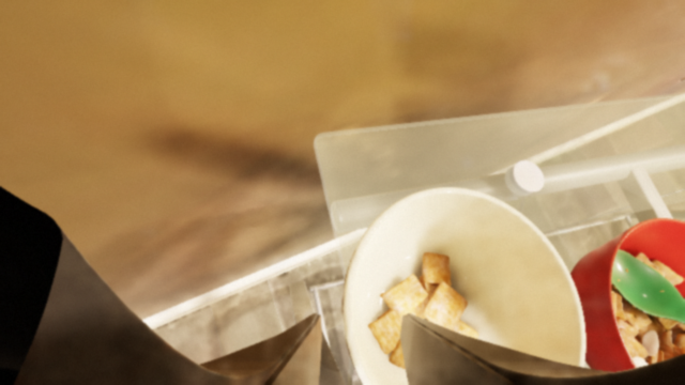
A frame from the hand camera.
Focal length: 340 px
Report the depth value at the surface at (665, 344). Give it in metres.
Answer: 0.216
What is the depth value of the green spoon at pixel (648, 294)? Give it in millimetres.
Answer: 225
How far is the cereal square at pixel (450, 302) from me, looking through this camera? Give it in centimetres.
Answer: 19.7
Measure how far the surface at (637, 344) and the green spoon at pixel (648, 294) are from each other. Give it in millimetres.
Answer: 36
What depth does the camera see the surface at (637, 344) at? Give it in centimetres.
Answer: 21.1
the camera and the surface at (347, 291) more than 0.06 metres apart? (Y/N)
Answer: Y
